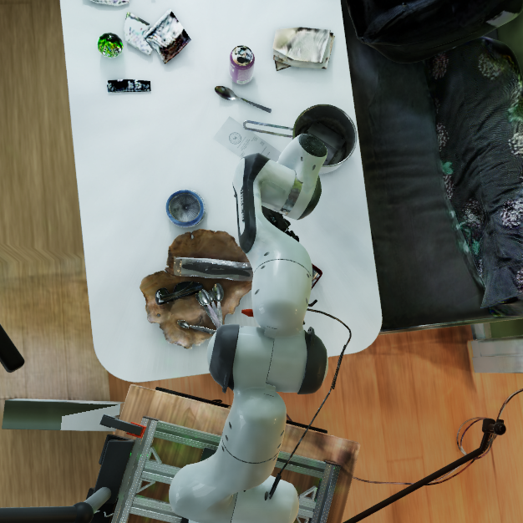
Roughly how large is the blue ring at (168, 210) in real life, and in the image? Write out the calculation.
Real span ≈ 9.9 cm
Edge pixels: (176, 191), (193, 225)
Span in the image = sqrt((193 - 176)^2 + (225 - 191)^2) = 38 px
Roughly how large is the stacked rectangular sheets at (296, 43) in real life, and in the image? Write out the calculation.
Real span ≈ 14.5 cm
Edge pixels: (274, 41), (325, 46)
Span in the image = sqrt((325 - 274)^2 + (46 - 41)^2) = 51 px
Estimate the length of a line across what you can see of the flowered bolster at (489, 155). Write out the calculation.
Real span ≈ 84.8 cm
Edge pixels: (469, 41), (519, 316)
Span in the image = sqrt((519 - 469)^2 + (316 - 41)^2) = 280 px
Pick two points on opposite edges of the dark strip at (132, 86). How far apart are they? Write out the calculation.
Real span ≈ 11.1 cm
Edge pixels: (106, 86), (150, 86)
Span in the image = 150 - 106 = 44 px
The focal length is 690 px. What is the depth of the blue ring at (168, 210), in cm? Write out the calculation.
Depth = focal length * real span / span in the image = 690 * 9.9 / 38 = 179.8 cm
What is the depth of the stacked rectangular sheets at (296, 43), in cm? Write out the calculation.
Depth = focal length * real span / span in the image = 690 * 14.5 / 51 = 196.2 cm
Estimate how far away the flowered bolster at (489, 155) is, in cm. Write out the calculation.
Depth = focal length * real span / span in the image = 690 * 84.8 / 280 = 209.0 cm
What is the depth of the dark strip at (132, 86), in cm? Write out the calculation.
Depth = focal length * real span / span in the image = 690 * 11.1 / 44 = 174.1 cm
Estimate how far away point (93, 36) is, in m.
1.855
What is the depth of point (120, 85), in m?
1.846
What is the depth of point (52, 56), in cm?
254.9
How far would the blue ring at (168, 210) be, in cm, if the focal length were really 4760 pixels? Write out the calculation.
Depth = focal length * real span / span in the image = 4760 * 9.9 / 38 = 1240.1 cm
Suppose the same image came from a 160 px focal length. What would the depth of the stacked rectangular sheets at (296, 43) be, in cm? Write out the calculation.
Depth = focal length * real span / span in the image = 160 * 14.5 / 51 = 45.5 cm
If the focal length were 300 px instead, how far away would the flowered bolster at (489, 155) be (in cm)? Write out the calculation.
Depth = focal length * real span / span in the image = 300 * 84.8 / 280 = 90.9 cm
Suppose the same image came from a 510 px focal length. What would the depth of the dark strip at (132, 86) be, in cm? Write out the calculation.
Depth = focal length * real span / span in the image = 510 * 11.1 / 44 = 128.7 cm
